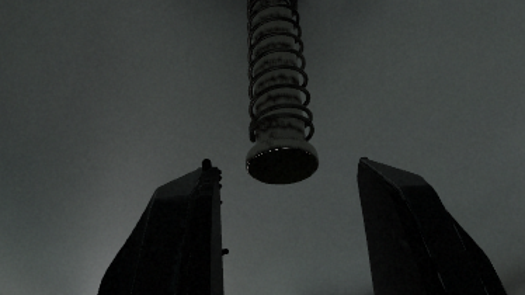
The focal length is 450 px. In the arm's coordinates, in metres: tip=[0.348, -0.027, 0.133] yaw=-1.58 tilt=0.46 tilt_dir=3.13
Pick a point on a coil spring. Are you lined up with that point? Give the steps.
Coil spring: pixel (282, 33)
Where the gripper would land: (273, 15)
Gap right in the image ≈ 0.001 m
Gap up in the image ≈ 0.012 m, ignoring height (the point only appears below the landing spot because of the viewpoint)
Image right, in the arm's axes = (cos(yaw), sin(yaw)) = (cos(-1.58), sin(-1.58)) = (-0.009, -1.000)
Image up, in the arm's axes = (-sin(yaw), cos(yaw)) = (1.000, -0.009)
Move = gap right * image right + gap up * image up = 0.001 * (-0.009, -1.000) + 0.012 * (1.000, -0.009) = (0.012, -0.001) m
Goal = tip + move = (0.348, -0.027) + (0.012, -0.001) = (0.360, -0.028) m
Distance to move = sqrt(0.012^2 + (-0.001)^2) = 0.012 m
Lined up (within 0.02 m)? 0.012 < 0.02, so yes
